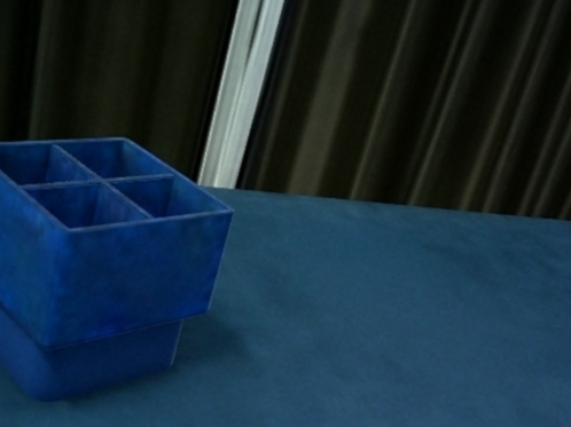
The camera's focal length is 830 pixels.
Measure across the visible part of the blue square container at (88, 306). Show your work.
True size ≈ 8.8 cm
Edge pixels: (90, 138), (101, 387)
Size in the image = √((101 - 90)² + (387 - 138)²) = 249 px
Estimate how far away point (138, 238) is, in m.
0.25
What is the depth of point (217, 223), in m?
0.27
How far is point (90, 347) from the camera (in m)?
0.26
